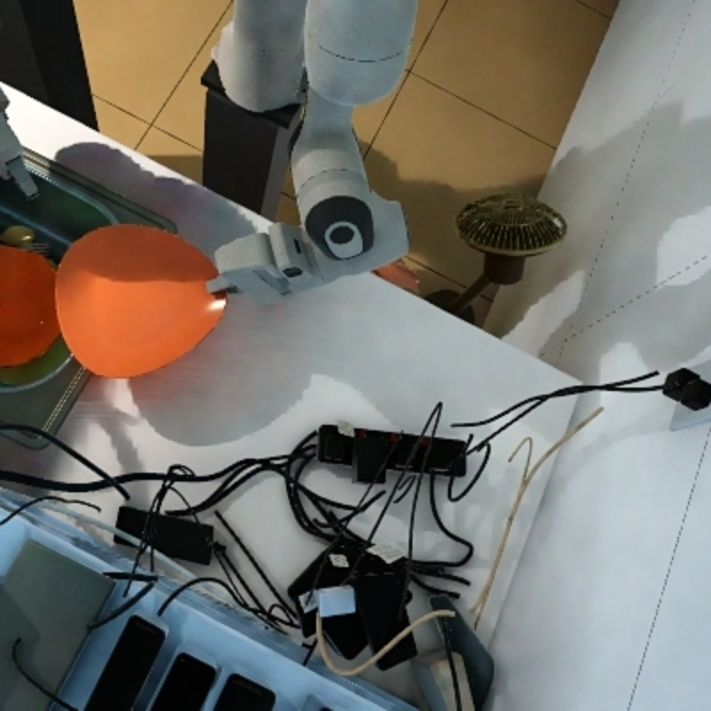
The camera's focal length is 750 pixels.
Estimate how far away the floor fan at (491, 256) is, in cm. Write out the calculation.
True size: about 21.6 cm
Opposite edges: (453, 216), (516, 282)
Size in pixels = sqrt((516 - 453)^2 + (282 - 216)^2) = 91 px
Distance = focal length * true size / size in pixels = 750 * 21.6 / 91 = 178.0 cm
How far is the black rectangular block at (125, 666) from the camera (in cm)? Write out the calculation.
True size: about 4.2 cm
Opposite edges: (108, 658), (147, 677)
Size in pixels = sqrt((147 - 108)^2 + (677 - 658)^2) = 43 px
Distance = focal length * true size / size in pixels = 750 * 4.2 / 43 = 73.3 cm
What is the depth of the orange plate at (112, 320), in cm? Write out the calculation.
True size: about 22.9 cm
Opposite edges: (62, 331), (207, 259)
Size in pixels = sqrt((207 - 62)^2 + (331 - 259)^2) = 162 px
Distance = focal length * true size / size in pixels = 750 * 22.9 / 162 = 106.0 cm
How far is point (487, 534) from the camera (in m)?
1.18
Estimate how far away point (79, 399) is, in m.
1.12
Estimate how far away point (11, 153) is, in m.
0.96
